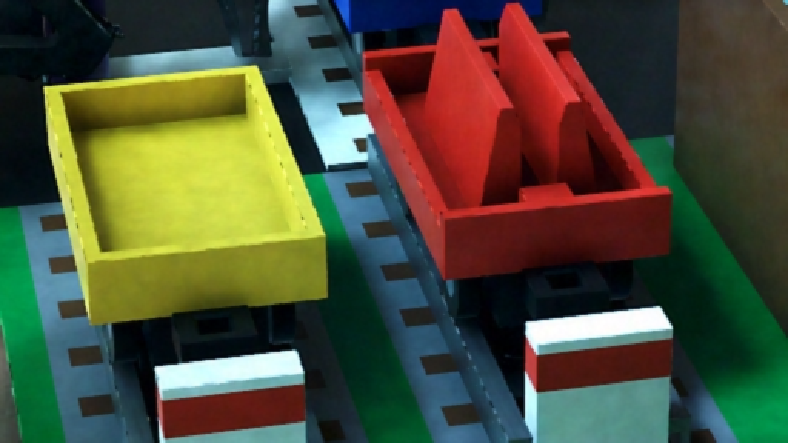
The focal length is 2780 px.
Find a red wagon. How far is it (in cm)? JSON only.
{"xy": [520, 208], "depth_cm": 65.5}
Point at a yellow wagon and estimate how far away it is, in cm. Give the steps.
Location: (203, 174)
Opposite edges: (74, 251), (309, 196)
Apparent size = sqrt((309 - 74)^2 + (251 - 196)^2) = 241 px
Real size ≈ 5.8 cm
Depth = focal length * real size / apparent size = 2780 * 5.8 / 241 = 66.9 cm
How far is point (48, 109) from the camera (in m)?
0.709
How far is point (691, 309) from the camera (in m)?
0.710
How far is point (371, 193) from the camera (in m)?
0.769
